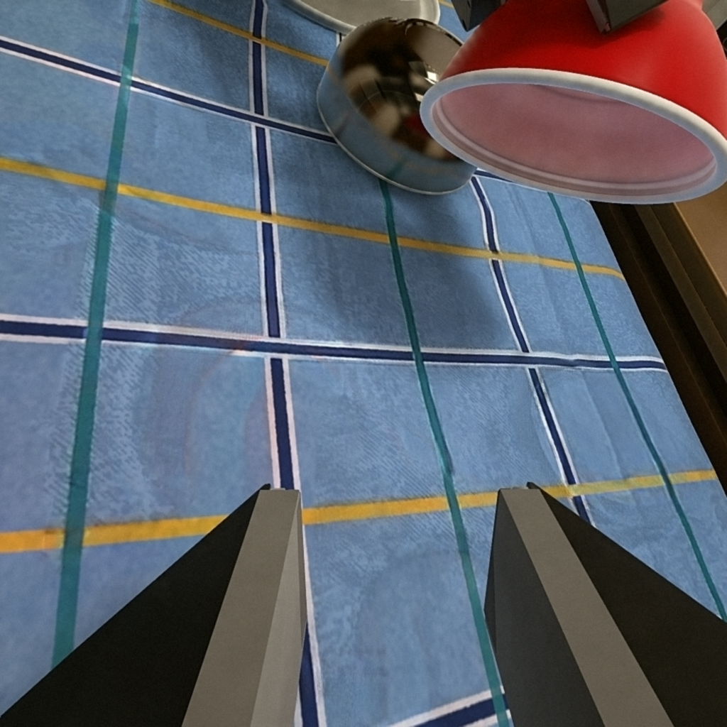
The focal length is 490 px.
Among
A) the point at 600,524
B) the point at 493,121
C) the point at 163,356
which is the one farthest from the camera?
the point at 600,524

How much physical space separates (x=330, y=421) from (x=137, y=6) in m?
0.285

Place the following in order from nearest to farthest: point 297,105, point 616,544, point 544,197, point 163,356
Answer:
1. point 616,544
2. point 163,356
3. point 297,105
4. point 544,197

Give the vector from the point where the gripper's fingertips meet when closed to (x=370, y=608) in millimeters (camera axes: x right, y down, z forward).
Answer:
(-3, 67, 116)

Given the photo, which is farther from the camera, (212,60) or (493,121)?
(212,60)

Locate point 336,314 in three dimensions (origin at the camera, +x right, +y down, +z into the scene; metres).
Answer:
(-0.015, -0.026, 0.259)

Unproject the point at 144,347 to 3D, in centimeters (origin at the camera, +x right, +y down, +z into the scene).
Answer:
(-9.2, -0.7, 20.3)

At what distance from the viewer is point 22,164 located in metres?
0.219

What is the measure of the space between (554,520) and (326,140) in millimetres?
310

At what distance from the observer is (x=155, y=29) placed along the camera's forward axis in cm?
29.8

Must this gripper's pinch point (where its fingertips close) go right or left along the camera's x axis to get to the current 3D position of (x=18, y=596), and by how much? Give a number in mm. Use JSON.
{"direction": "left", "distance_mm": 112}

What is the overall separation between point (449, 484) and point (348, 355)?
81 mm

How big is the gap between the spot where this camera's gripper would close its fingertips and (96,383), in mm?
156

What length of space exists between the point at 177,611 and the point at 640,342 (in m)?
0.378

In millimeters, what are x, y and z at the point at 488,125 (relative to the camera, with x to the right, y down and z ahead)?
(61, -116, 237)

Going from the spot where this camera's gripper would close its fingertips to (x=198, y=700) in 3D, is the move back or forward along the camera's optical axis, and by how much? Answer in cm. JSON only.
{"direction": "back", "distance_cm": 3.5}

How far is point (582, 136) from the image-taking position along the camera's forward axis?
9.31 inches

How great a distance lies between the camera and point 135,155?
250 mm

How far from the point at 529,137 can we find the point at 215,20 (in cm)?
23.2

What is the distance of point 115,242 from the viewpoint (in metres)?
0.221

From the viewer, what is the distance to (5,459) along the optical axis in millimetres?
165

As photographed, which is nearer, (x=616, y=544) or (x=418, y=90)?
(x=616, y=544)

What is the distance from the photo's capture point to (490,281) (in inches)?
12.77

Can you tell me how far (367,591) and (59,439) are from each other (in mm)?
131

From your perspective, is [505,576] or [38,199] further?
[38,199]

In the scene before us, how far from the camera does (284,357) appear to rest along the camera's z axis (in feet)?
0.764

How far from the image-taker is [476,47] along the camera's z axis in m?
0.165
